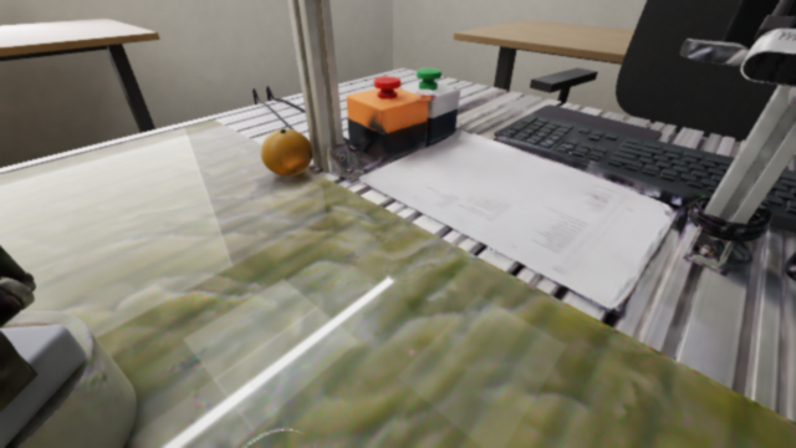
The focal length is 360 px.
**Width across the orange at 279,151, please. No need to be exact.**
About 6cm.

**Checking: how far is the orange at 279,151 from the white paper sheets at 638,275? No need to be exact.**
About 38cm.

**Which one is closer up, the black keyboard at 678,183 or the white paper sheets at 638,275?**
The white paper sheets.

